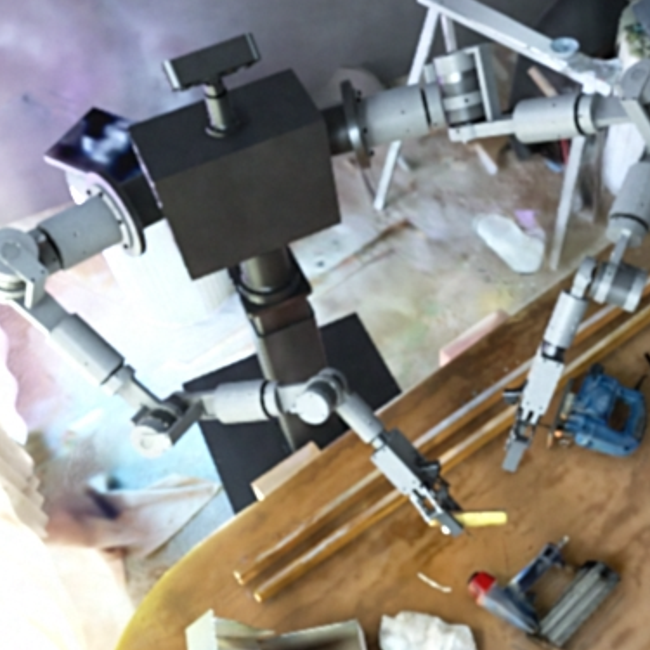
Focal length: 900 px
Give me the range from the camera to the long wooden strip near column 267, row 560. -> 1.80 metres
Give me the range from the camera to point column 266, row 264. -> 1.86 metres
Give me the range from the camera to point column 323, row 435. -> 2.37 metres
